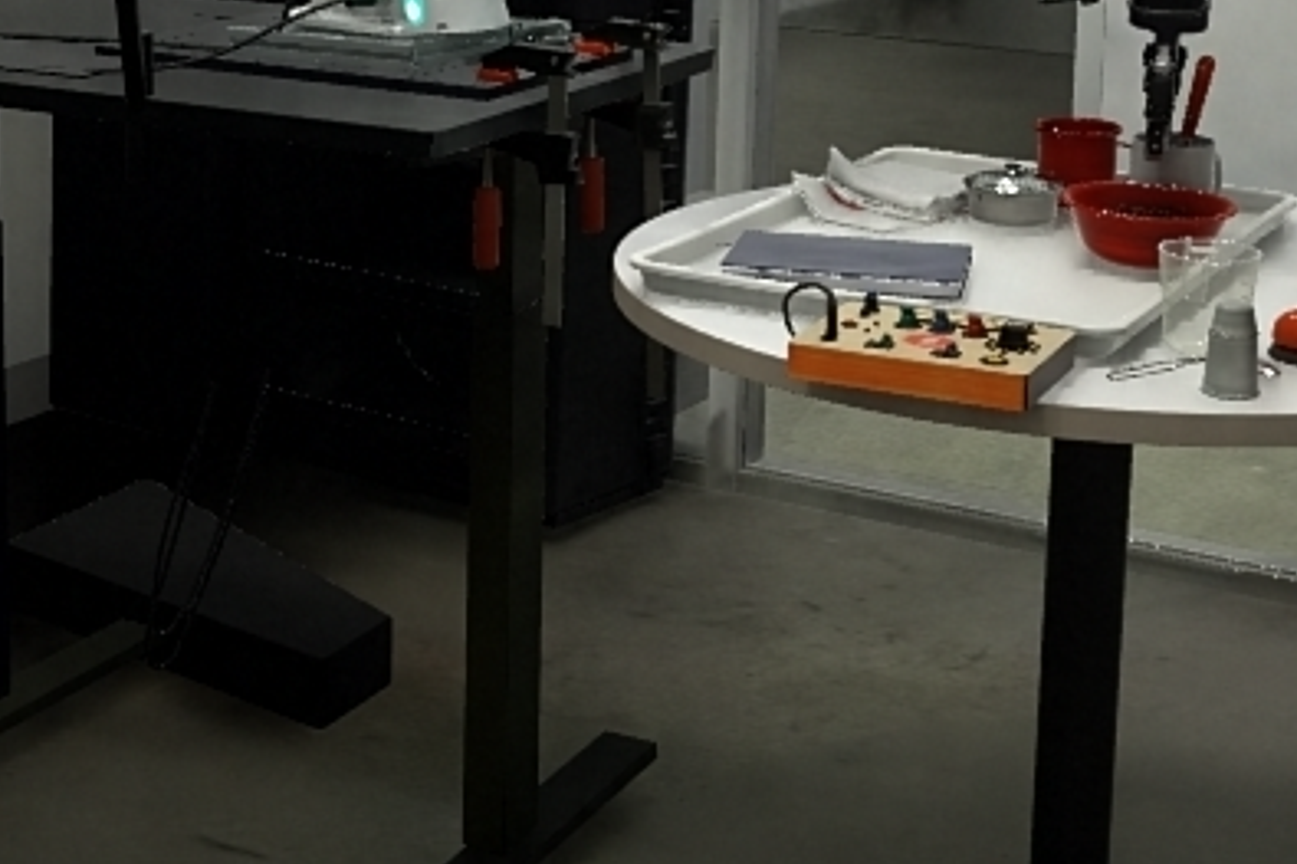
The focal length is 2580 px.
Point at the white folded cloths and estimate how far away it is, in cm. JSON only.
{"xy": [921, 188], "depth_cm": 262.5}
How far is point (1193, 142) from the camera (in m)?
2.551
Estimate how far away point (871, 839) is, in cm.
287.0
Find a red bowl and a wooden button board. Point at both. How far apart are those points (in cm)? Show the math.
Red bowl: pixel (1091, 202), depth ~ 247.3 cm
Wooden button board: pixel (924, 343), depth ~ 202.6 cm
Gap in the image plane ~ 23.5 cm
Depth gap = 247.3 - 202.6 = 44.7 cm
Total distance = sqrt(gap in the image plane**2 + depth gap**2) = sqrt(23.5**2 + 44.7**2) = 50.5 cm
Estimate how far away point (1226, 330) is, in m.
1.988
